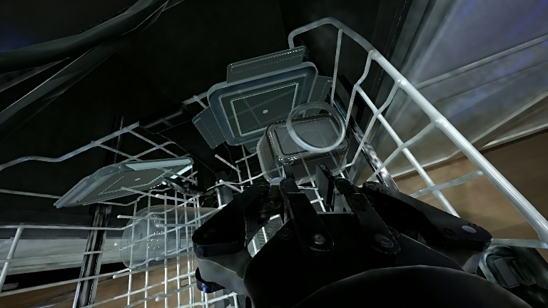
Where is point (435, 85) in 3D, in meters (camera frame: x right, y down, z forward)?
(0.203, -0.085, 0.221)

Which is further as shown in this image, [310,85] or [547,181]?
[547,181]

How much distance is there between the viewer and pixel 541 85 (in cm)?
32.5

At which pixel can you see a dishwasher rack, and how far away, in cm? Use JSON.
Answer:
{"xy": [516, 275], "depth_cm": 10.6}

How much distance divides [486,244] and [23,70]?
283mm

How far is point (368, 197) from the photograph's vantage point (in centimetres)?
11.8

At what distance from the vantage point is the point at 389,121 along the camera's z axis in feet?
0.91

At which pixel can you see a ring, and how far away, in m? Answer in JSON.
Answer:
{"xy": [333, 113], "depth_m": 0.283}

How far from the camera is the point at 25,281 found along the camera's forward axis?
46.2 centimetres

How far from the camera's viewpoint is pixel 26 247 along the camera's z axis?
324 mm

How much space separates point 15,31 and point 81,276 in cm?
39.9

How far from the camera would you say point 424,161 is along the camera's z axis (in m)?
0.61

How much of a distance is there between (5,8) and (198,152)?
10.89 inches

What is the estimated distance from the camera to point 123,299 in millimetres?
905

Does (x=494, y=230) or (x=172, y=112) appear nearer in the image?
(x=172, y=112)

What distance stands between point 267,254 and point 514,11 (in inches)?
11.73

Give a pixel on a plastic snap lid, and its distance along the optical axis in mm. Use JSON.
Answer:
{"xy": [251, 113], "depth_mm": 267}

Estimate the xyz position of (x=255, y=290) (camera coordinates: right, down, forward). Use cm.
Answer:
(-0.6, 4.6, 5.9)

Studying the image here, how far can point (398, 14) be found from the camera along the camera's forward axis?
6.46 inches

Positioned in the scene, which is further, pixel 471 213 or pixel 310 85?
pixel 471 213
